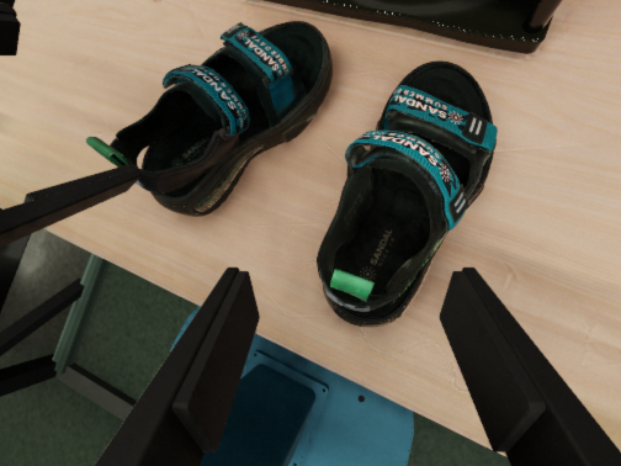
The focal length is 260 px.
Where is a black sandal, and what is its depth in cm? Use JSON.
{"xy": [426, 174], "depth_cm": 12.4}
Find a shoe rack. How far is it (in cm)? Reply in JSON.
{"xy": [507, 31], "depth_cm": 19.1}
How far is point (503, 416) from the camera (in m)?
0.06
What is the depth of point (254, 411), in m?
0.41
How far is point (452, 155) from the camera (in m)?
0.18
